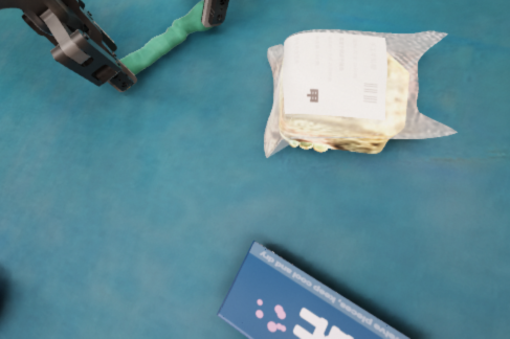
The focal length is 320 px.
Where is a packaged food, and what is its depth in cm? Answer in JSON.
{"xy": [341, 88], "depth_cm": 21.6}
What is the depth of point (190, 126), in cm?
30.6
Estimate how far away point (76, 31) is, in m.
0.215
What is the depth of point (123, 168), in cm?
30.6
